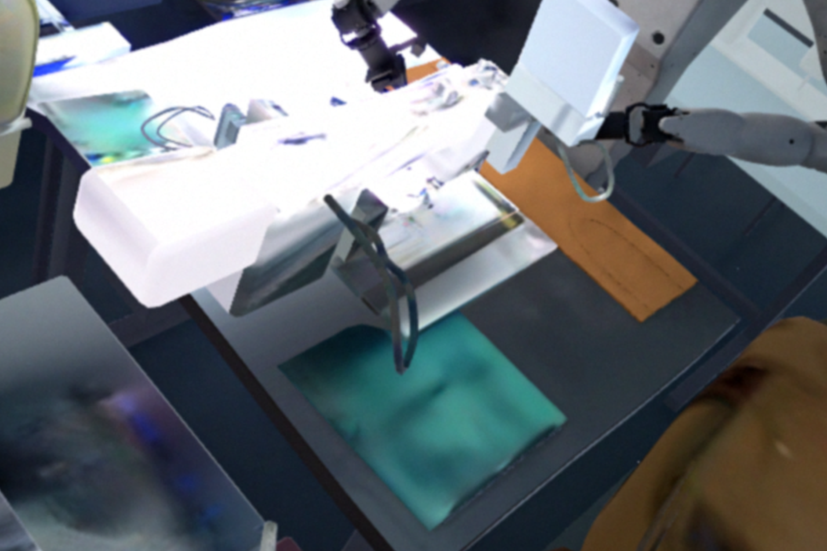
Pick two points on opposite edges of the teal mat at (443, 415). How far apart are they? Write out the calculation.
True span ≈ 34.9 cm
Edges: (359, 324), (500, 477)
Apparent span = √((500 - 359)² + (477 - 324)²) = 208 px
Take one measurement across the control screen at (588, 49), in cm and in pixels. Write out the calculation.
True span ≈ 16.7 cm
Edges: (531, 27), (622, 63)
Apparent span = √((622 - 531)² + (63 - 27)²) = 98 px
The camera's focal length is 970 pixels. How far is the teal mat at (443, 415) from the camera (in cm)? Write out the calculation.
Depth = focal length × true span / apparent span = 970 × 34.9 / 208 = 162.8 cm
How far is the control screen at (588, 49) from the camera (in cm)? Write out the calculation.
Depth = focal length × true span / apparent span = 970 × 16.7 / 98 = 165.3 cm
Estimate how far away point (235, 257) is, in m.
1.442
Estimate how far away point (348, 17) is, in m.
1.936
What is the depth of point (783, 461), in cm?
200.9
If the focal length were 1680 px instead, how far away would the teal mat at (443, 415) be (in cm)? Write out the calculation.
Depth = focal length × true span / apparent span = 1680 × 34.9 / 208 = 281.9 cm
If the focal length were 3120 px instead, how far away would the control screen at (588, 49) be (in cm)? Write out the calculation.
Depth = focal length × true span / apparent span = 3120 × 16.7 / 98 = 531.7 cm
